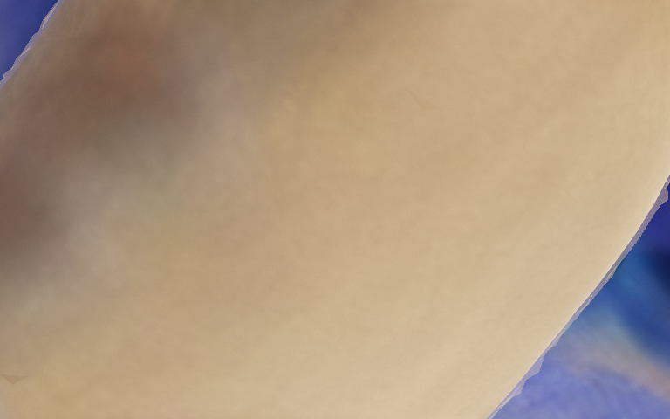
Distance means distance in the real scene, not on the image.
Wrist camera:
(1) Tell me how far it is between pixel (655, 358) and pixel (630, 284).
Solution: 1.6 cm.
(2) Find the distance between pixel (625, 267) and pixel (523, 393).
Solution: 3.3 cm.
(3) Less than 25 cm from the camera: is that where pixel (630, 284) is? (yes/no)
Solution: Yes.
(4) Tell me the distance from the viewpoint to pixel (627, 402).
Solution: 13.4 cm.
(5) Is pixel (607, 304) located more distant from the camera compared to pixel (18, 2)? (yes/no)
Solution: Yes.
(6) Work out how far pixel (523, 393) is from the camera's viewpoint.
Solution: 14.0 cm.
